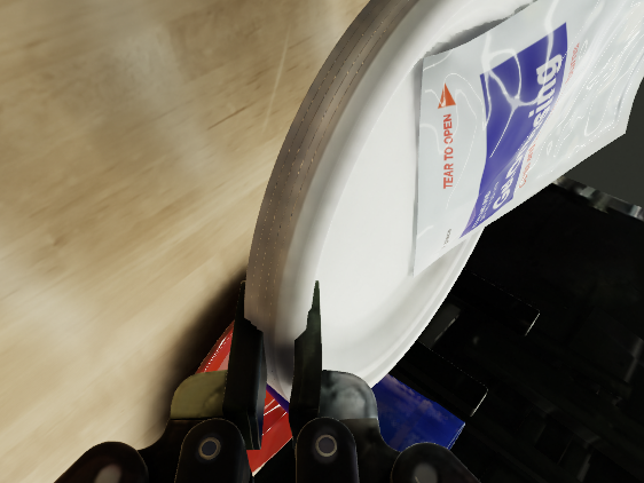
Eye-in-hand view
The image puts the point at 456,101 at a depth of 142 mm.
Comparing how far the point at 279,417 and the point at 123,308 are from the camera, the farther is the point at 279,417.
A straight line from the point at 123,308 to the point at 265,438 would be 262 mm long.
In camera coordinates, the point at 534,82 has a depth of 152 mm.
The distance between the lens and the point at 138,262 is 226 mm.
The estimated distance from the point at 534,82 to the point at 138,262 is 186 mm.
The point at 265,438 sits 440 mm from the camera.
